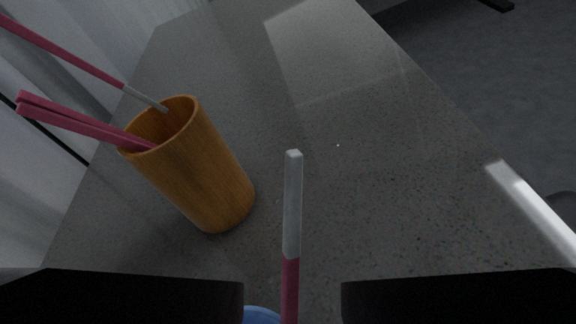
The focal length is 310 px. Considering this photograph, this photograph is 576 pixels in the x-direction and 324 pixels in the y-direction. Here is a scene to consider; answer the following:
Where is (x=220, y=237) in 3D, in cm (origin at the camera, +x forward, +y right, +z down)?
(33.4, -7.2, 8.1)

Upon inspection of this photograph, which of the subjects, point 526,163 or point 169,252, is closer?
point 169,252

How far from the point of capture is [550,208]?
24.2cm

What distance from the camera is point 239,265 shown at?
0.993ft

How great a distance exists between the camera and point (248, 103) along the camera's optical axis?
0.499m

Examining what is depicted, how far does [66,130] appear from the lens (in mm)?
562

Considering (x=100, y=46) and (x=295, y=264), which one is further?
(x=100, y=46)

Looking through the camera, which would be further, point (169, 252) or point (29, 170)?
point (29, 170)

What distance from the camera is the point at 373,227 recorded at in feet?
0.923

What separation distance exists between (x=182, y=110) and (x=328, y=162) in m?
0.166

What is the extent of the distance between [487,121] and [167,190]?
1.567 metres

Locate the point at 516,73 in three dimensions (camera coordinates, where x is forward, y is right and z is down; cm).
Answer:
(158.1, 116.4, -45.3)

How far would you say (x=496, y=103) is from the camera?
4.892 ft

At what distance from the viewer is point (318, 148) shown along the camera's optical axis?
375mm

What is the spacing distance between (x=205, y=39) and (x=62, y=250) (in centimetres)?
56.6

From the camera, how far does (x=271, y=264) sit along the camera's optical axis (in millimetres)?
291

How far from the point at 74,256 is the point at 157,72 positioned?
478 mm
